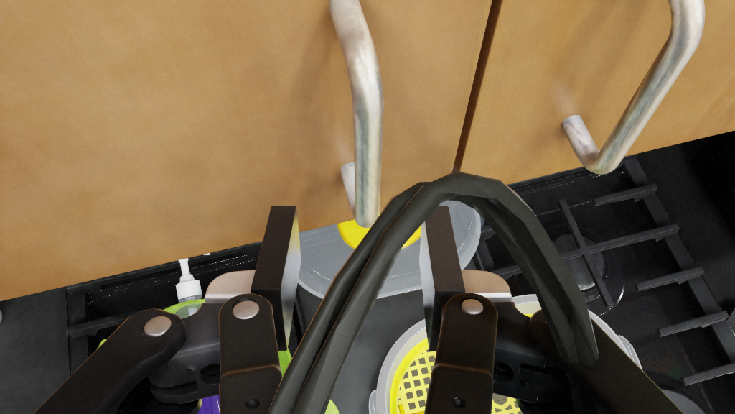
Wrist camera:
Measured from the camera, the farther of the grate near (657, 221) and the spot at (171, 39) is the grate near (657, 221).
Of the yellow steamer basket insert near (403, 407) and the spot at (115, 302), nearest the camera position is the yellow steamer basket insert near (403, 407).
In this photo, of the spot at (158, 213) and the spot at (232, 46), the more distant one is the spot at (158, 213).
The front-to-back separation from the spot at (449, 366) back to the spot at (258, 210) is 0.166 m.
From the viewpoint of this photo, the spot at (467, 397) is 0.113 m away.
From the spot at (467, 397) to the yellow steamer basket insert near (403, 407) it is 0.567 m.
Measured in 3D, the distance from the spot at (232, 46) to the grate near (657, 221) is 0.721 m.
